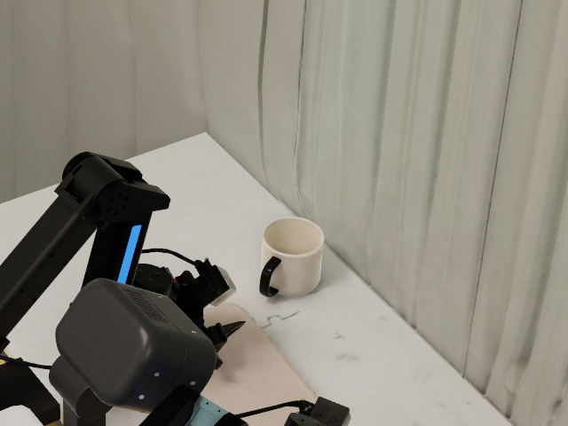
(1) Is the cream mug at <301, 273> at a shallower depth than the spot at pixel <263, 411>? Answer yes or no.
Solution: No
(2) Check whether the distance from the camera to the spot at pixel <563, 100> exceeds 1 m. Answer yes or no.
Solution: Yes
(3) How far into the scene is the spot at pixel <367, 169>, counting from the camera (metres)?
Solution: 2.89 m
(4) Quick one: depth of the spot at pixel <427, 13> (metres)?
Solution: 2.63 m
